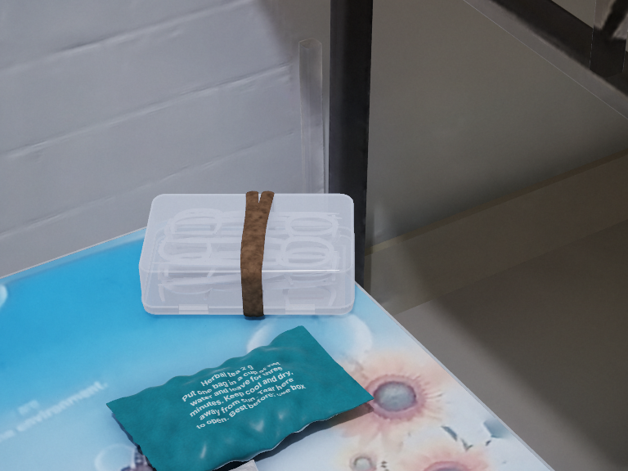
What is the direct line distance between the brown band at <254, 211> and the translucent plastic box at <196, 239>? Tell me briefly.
Just about 29 millimetres.
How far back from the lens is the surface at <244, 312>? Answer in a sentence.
Its depth is about 541 millimetres.
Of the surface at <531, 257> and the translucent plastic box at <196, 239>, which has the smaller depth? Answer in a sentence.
The translucent plastic box at <196, 239> sits closer.
